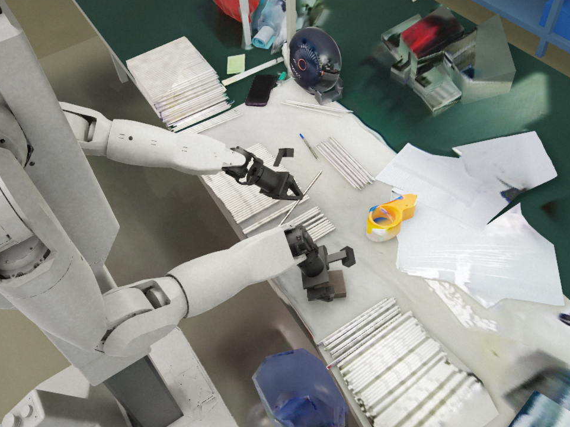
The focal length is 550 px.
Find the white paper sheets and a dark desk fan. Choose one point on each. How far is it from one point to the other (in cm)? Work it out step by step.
White paper sheets: pixel (512, 172), depth ≈ 159.6 cm
Dark desk fan: pixel (317, 53), depth ≈ 178.3 cm
Difference across the image ≈ 68.0 cm
Depth difference = 178.3 - 159.6 = 18.7 cm
Straight-line distance = √(difference across the image² + depth difference²) = √(68.0² + 18.7²) = 70.5 cm
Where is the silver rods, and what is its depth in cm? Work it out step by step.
Position in the image: (416, 414)
Edge pixels: (371, 425), (458, 359)
Span in the image = √((458 - 371)² + (425 - 359)²) = 109 px
Real span ≈ 25.5 cm
Depth = focal length × real span / span in the image = 550 × 25.5 / 109 = 128.7 cm
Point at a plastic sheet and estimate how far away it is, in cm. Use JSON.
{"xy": [479, 267], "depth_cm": 142.3}
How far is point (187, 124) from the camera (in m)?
1.881
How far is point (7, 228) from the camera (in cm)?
61.6
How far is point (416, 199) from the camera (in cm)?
152.1
